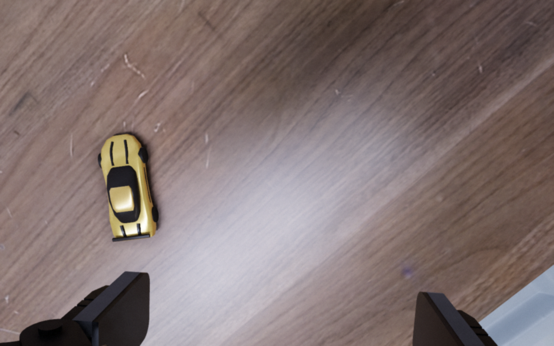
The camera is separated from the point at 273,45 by 0.297 m.
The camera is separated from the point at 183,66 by 0.303 m.
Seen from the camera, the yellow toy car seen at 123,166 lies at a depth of 0.302 m.
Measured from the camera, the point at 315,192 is 0.309 m away.
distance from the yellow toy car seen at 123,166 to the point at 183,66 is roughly 0.079 m
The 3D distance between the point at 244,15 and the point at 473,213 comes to 0.203 m.
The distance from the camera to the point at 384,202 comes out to 0.306 m.
